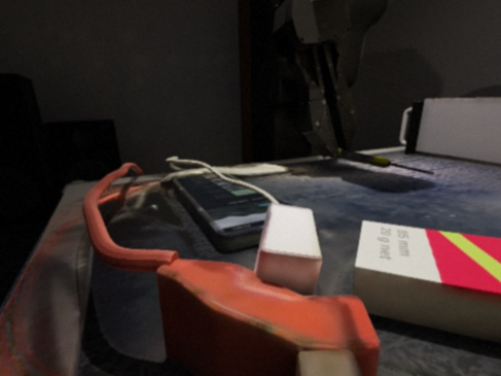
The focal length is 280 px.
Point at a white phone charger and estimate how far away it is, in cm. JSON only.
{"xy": [288, 228], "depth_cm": 12.0}
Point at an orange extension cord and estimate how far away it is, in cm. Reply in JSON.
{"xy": [242, 320], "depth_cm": 7.9}
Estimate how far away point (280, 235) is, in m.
0.112
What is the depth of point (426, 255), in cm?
13.0
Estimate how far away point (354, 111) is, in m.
0.366
